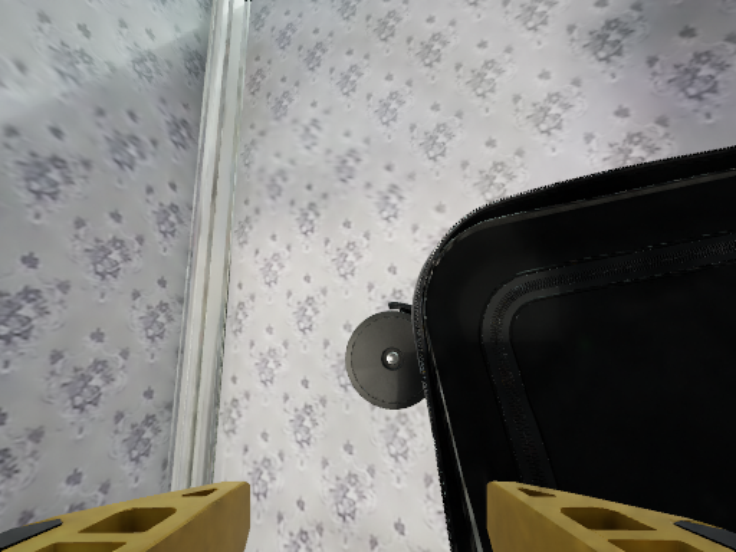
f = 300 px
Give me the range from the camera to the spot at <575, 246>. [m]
Roughly 0.148 metres.

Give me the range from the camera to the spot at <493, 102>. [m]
Roughly 0.335 metres.

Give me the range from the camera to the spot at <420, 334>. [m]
Roughly 0.128 metres.

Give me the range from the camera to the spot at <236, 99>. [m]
Roughly 0.501 metres.

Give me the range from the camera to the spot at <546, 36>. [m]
Roughly 0.326 metres.

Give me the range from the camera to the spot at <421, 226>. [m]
Roughly 0.341 metres.

